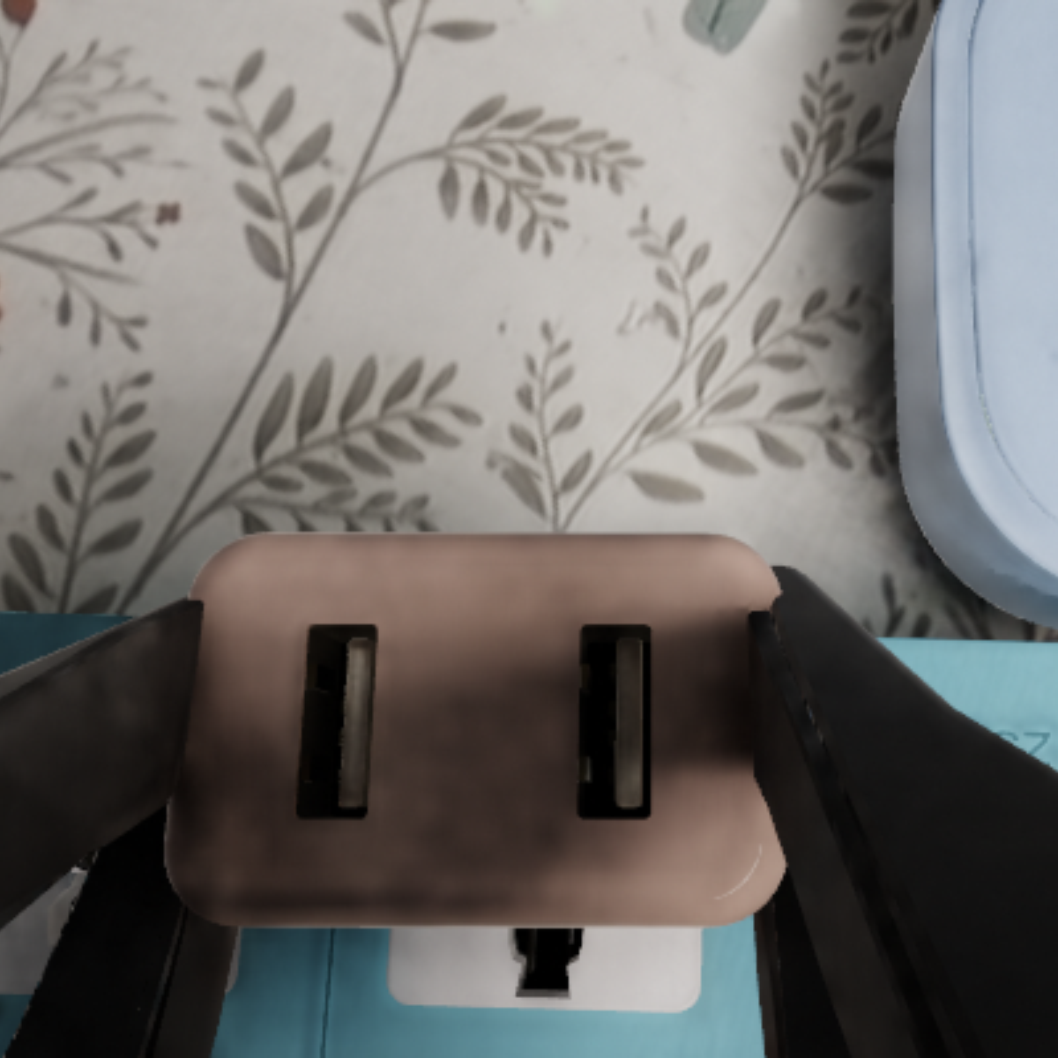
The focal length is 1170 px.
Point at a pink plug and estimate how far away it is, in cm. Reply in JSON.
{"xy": [448, 673], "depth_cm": 7.7}
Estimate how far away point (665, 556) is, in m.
0.08
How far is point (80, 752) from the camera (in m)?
0.06
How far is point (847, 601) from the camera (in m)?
0.17
